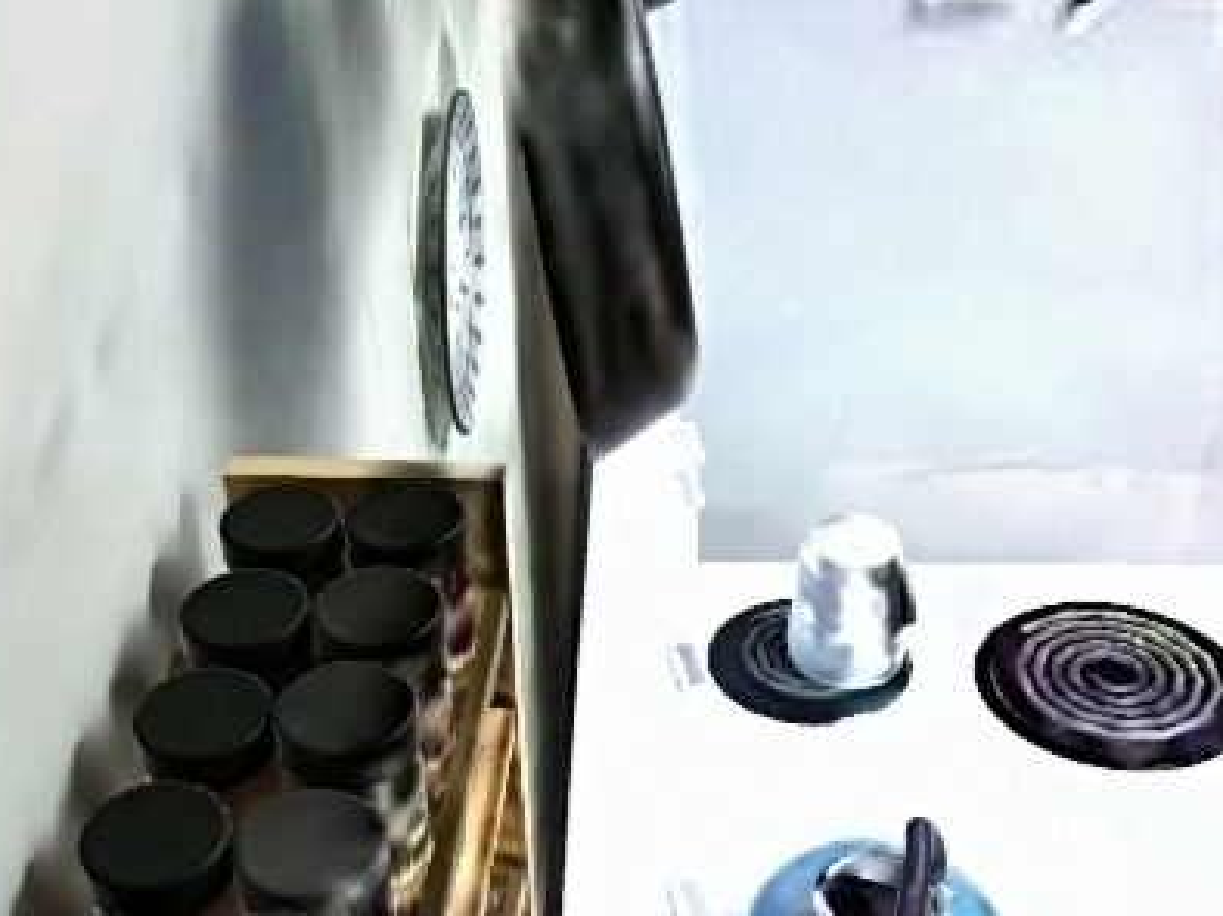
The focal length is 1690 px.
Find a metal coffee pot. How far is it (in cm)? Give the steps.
Location: (845, 594)
Endpoints: (842, 689), (869, 515)
Size in the image = sqrt((869 - 842)**2 + (689 - 515)**2) = 176 px
Actual size ~ 15.8 cm
Distance from the camera = focal length * actual size / size in the image = 1690 * 15.8 / 176 = 151.7 cm
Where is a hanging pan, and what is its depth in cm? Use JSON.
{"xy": [609, 197], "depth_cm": 58.7}
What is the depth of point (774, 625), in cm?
161.2
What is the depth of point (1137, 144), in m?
1.613
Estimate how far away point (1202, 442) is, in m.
1.797
